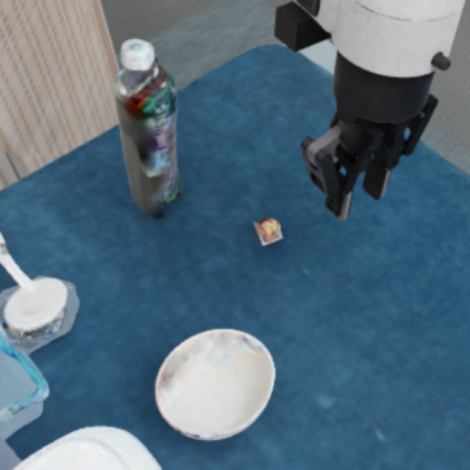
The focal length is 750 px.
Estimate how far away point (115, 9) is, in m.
2.34
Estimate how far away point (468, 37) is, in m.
2.29
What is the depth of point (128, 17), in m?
2.32
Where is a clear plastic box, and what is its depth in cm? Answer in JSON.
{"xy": [17, 419], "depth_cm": 72.2}
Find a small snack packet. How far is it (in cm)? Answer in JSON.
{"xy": [272, 234], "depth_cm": 88.3}
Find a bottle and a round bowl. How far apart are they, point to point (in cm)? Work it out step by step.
Bottle: at (150, 111), depth: about 78.2 cm
Round bowl: at (240, 387), depth: about 77.1 cm
Difference across the image: about 30.2 cm
Depth difference = 78.2 - 77.1 = 1.1 cm
Total distance = sqrt(difference across the image^2 + depth difference^2) = sqrt(30.2^2 + 1.1^2) = 30.2 cm
